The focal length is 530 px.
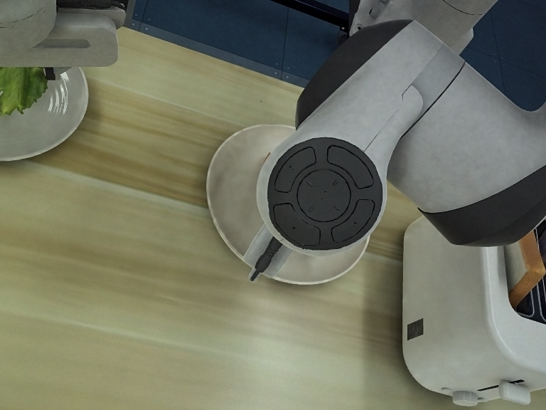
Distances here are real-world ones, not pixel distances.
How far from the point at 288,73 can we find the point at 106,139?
1.264 meters

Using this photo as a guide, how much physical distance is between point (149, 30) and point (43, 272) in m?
1.303

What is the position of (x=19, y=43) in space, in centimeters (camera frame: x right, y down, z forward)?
(-20.3, -13.0, 41.8)

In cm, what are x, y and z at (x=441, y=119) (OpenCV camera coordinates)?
(10.6, -5.4, 34.3)

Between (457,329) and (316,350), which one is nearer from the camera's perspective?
(457,329)

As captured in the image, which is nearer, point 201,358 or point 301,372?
point 201,358

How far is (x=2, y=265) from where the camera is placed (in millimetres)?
517

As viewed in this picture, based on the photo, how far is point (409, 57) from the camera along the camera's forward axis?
0.344 m

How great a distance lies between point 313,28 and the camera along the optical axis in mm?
1961

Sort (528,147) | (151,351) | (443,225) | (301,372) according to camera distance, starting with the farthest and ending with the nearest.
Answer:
(301,372) > (151,351) > (443,225) > (528,147)

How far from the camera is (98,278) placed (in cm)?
54.7

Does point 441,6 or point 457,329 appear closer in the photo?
point 457,329

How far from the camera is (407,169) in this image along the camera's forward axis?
14.32 inches

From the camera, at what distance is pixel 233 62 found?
1737mm

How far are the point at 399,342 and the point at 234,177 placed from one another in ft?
0.932

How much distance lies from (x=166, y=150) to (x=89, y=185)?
0.105 metres

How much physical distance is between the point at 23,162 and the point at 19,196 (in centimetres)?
4.1

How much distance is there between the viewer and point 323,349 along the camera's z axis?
610 mm

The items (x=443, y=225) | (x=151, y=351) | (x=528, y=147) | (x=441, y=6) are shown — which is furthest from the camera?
(x=441, y=6)

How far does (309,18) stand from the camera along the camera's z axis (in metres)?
1.979

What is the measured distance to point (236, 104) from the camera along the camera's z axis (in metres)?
0.723

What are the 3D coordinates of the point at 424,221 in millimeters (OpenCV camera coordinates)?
(189, 20, 676)

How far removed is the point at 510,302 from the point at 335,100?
0.346 m
